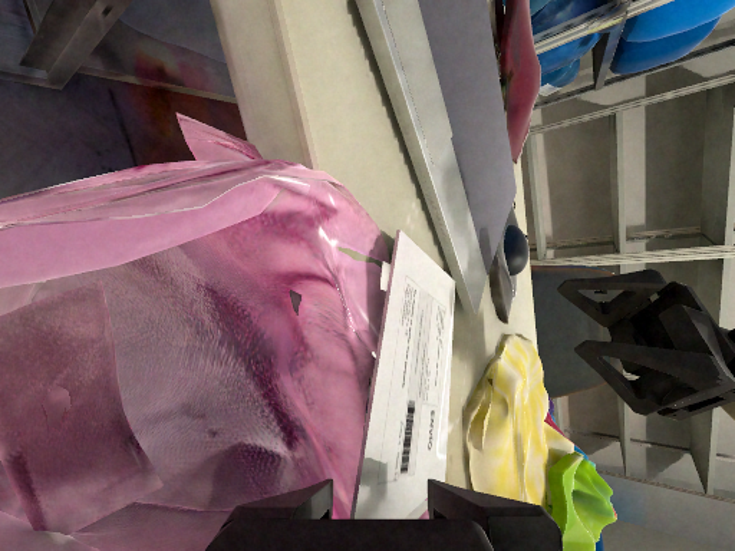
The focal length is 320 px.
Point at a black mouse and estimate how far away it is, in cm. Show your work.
Location: (511, 253)
Edge pixels: (516, 226), (516, 274)
Apparent span = 274 - 226 = 48 px
Physical span ≈ 7.6 cm
Distance from the camera = focal length * physical span / apparent span = 320 * 7.6 / 48 = 50.7 cm
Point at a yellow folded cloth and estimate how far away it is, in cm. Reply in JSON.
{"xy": [508, 392], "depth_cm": 36.7}
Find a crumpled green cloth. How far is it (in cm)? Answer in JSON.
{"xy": [582, 484], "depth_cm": 51.7}
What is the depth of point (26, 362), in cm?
20.5
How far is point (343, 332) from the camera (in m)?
0.16
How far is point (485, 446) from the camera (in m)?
0.29
